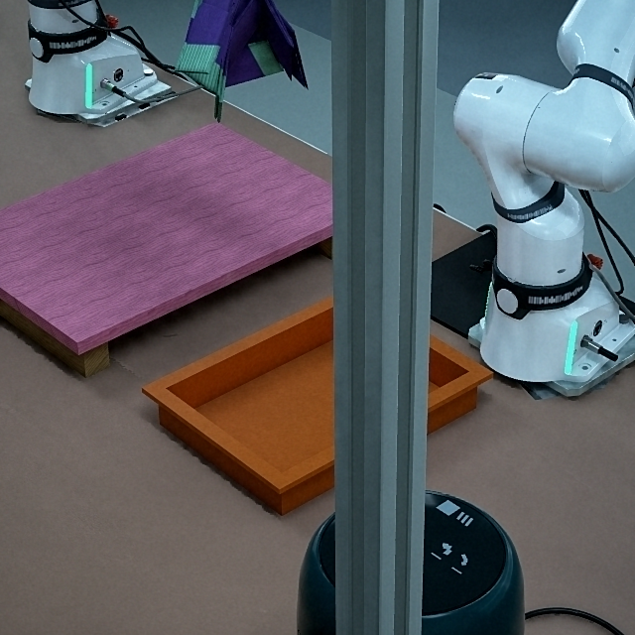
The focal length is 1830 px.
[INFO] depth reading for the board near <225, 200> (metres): 2.70
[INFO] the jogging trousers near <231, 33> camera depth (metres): 2.09
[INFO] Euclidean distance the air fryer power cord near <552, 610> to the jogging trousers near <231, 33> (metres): 0.75
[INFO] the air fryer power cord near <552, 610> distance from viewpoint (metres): 2.07
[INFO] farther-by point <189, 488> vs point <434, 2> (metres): 1.34
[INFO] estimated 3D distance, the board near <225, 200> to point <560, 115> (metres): 0.64
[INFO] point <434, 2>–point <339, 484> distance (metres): 0.32
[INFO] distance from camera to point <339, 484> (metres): 1.10
